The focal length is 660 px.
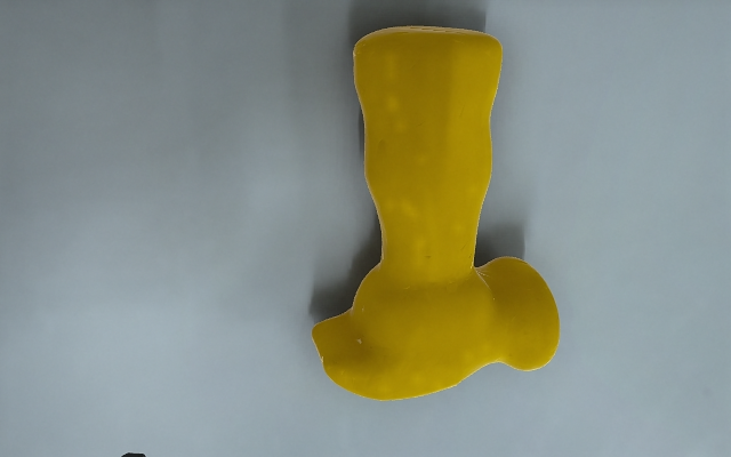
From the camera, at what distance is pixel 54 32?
0.162 m

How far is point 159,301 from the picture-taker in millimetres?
204

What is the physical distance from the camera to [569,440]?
29.6 cm

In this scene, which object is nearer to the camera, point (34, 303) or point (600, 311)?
point (34, 303)

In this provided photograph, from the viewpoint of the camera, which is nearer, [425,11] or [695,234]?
[425,11]

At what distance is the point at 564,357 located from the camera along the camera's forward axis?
10.63 inches

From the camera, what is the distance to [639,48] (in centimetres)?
21.3

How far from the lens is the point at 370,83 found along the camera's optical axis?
0.170 m

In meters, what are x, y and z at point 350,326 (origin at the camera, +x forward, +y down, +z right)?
(0.210, 0.031, -0.005)

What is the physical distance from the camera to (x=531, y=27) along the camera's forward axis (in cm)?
19.9

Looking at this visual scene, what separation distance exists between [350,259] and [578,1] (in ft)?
0.348

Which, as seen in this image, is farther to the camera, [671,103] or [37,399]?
[671,103]

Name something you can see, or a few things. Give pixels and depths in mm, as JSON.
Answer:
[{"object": "yellow toy hammer", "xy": [483, 321], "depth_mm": 198}]

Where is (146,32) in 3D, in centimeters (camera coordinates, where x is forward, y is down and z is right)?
(16.8, -5.0, -5.5)

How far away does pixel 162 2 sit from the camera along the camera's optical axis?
0.166m

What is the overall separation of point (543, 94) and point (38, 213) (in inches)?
6.04

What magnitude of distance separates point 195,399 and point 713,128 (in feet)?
0.674

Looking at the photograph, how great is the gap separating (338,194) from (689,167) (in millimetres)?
133
